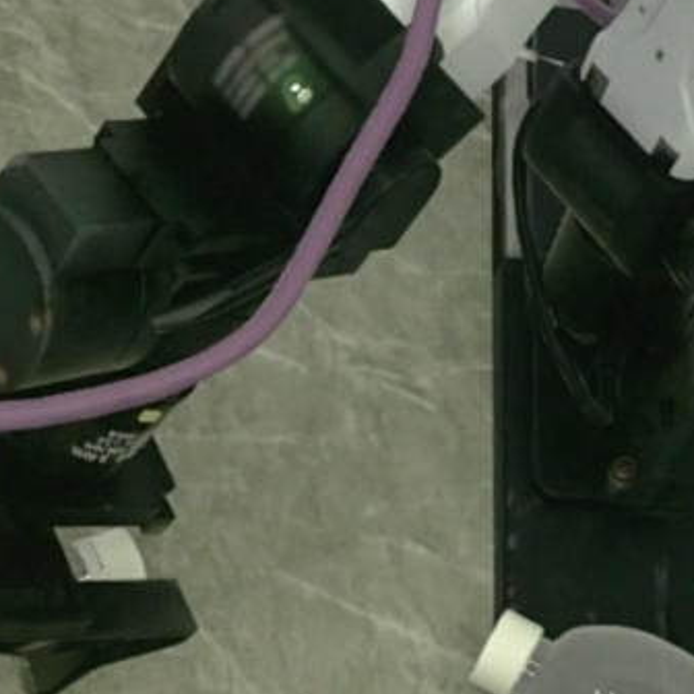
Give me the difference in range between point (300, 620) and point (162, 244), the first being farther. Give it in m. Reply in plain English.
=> 0.257 meters farther.
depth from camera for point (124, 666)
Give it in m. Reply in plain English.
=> Approximately 1.043 meters.
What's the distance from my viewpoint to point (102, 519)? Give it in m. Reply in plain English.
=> Estimated at 0.908 meters.
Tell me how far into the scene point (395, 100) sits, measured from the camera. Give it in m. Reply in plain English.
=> Point (395, 100) sits about 0.769 meters away.
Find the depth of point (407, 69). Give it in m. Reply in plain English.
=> Depth: 0.773 meters.
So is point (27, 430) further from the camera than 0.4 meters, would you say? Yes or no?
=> yes
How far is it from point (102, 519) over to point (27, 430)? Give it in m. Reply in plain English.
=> 0.045 meters or so.
